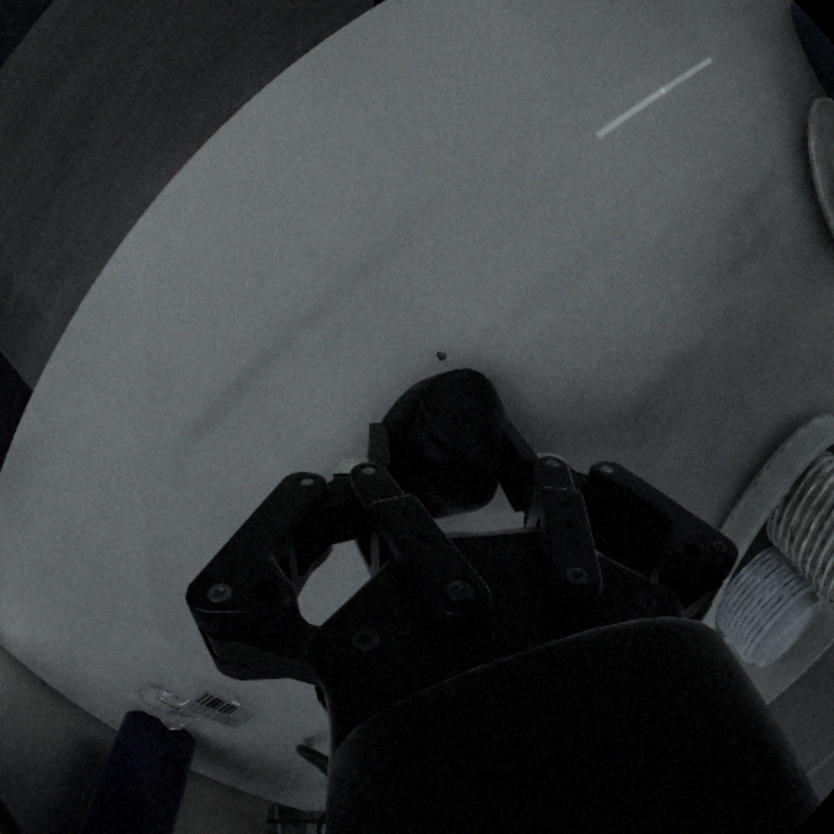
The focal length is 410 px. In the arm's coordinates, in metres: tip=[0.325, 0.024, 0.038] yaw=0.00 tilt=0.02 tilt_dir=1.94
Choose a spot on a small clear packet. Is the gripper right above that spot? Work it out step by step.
Small clear packet: at (184, 700)
Going straight down, the gripper lands at: (432, 422)
Error right in the picture ≈ -0.200 m
Error up in the picture ≈ -0.258 m
Picture right, in the arm's axes = (cos(yaw), sin(yaw)) = (cos(0.00), sin(0.00)) = (1.000, 0.000)
Picture up, in the arm's axes = (-sin(yaw), cos(yaw)) = (0.000, 1.000)
Move = error right × picture right + error up × picture up = -0.200 × (1.000, 0.000) + (-0.258) × (0.000, 1.000) = (-0.200, -0.258) m
Target = tip + move = (0.325, 0.024) + (-0.200, -0.258) = (0.125, -0.234) m
Length of the move = √((-0.200)² + (-0.258)²) = 0.326 m
Lined up (within 0.02 m)? 0.326 ≥ 0.02, so no
